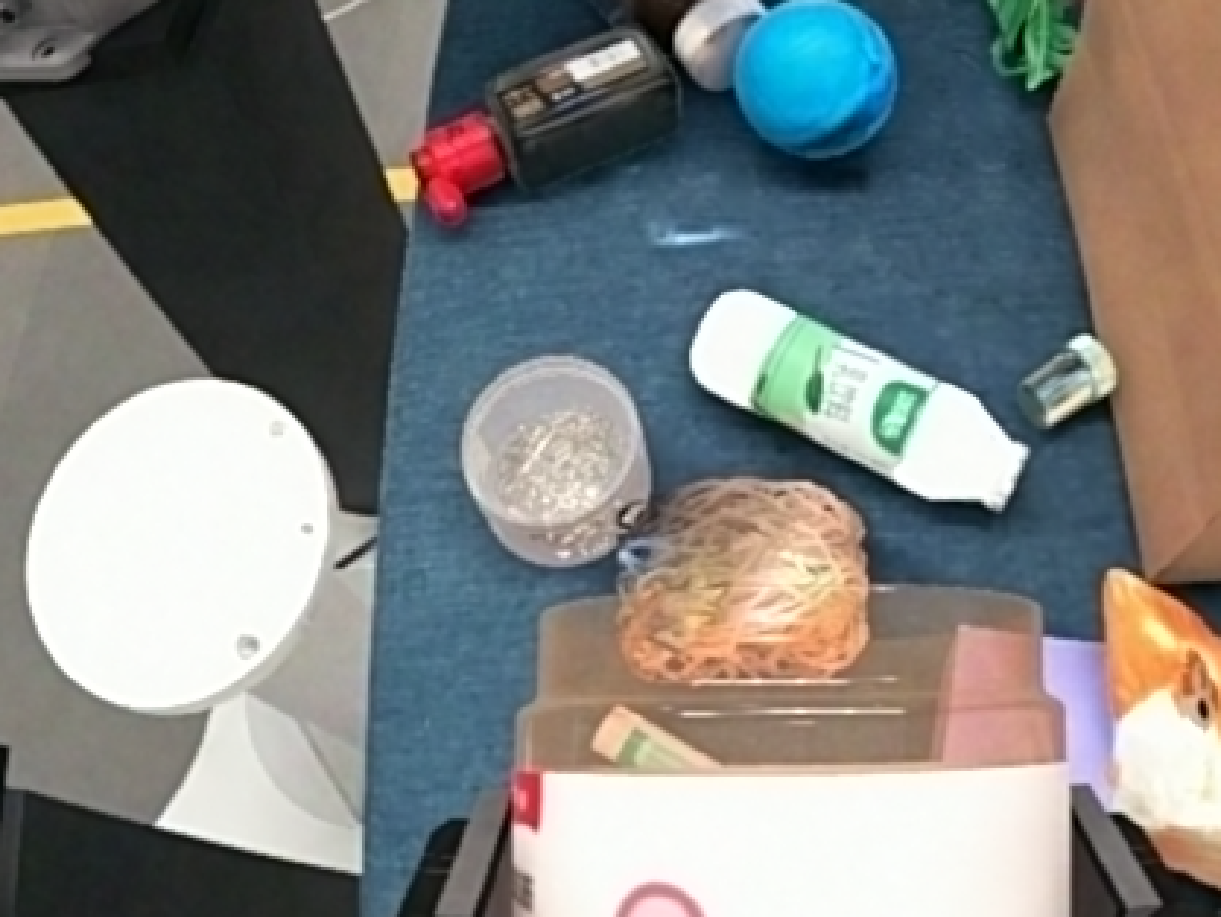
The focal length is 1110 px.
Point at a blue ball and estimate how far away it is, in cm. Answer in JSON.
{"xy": [842, 68], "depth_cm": 39.6}
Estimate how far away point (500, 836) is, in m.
0.153
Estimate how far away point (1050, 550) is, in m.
0.376
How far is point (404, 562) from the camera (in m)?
0.375
